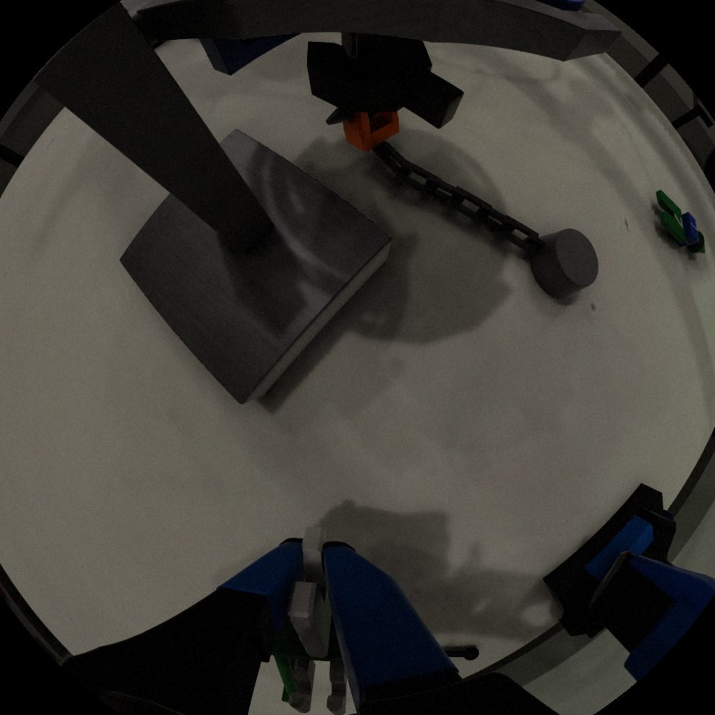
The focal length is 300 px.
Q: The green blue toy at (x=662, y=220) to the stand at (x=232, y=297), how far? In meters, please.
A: 0.281 meters.
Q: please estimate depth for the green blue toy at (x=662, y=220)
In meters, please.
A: 0.114 meters.
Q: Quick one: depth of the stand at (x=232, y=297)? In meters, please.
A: 0.102 meters.
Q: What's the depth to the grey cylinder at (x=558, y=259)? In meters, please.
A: 0.108 meters.
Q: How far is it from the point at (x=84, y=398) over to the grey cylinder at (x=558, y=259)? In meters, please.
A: 0.279 meters.
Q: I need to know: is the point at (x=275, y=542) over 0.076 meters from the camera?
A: Yep.
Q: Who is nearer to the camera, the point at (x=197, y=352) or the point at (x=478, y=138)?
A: The point at (x=197, y=352).
